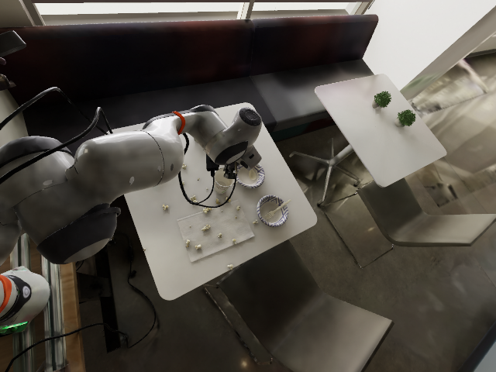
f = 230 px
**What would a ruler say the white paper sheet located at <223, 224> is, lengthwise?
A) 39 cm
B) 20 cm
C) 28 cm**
C

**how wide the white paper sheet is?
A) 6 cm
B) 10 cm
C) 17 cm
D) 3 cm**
C

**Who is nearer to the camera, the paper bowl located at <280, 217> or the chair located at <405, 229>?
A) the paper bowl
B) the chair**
A

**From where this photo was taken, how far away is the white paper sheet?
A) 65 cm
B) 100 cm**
B

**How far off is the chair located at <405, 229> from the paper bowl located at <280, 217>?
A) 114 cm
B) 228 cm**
A

